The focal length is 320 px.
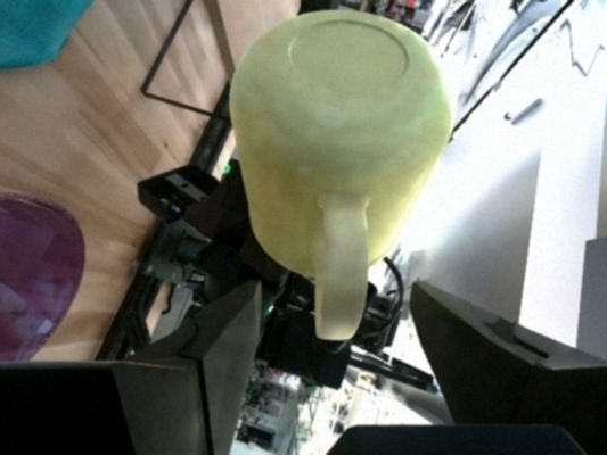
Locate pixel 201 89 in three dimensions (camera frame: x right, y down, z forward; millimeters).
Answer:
(-176, -239, 553)

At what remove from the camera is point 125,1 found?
1.115 feet

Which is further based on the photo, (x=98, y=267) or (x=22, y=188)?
(x=98, y=267)

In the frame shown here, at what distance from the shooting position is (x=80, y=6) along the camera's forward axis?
0.252 meters

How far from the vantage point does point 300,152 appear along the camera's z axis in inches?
3.64

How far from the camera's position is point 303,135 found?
0.297 ft

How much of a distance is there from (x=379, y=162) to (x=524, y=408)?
0.065m

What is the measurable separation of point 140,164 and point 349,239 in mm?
448

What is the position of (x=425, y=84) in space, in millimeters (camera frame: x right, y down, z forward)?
(37, -43, 96)

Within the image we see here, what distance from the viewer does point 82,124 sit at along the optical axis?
33.7cm

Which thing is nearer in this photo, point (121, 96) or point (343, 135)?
point (343, 135)

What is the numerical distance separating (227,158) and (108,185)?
402mm

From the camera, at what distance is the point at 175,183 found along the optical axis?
0.239m

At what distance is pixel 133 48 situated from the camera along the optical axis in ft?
1.221

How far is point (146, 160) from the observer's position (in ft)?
1.531

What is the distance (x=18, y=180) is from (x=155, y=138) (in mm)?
204

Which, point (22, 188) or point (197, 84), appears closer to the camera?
point (22, 188)
